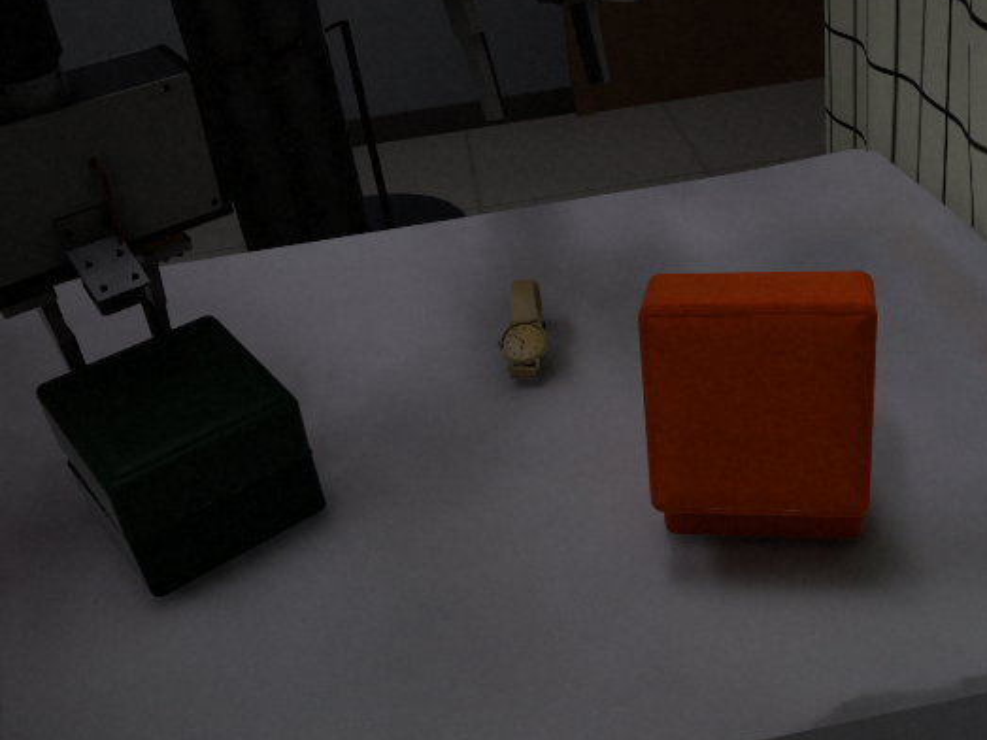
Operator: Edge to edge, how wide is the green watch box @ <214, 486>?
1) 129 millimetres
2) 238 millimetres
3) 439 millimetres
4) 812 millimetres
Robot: 1
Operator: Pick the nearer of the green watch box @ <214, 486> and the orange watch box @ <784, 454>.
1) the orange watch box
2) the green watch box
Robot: 1
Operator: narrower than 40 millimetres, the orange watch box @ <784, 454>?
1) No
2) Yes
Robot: 1
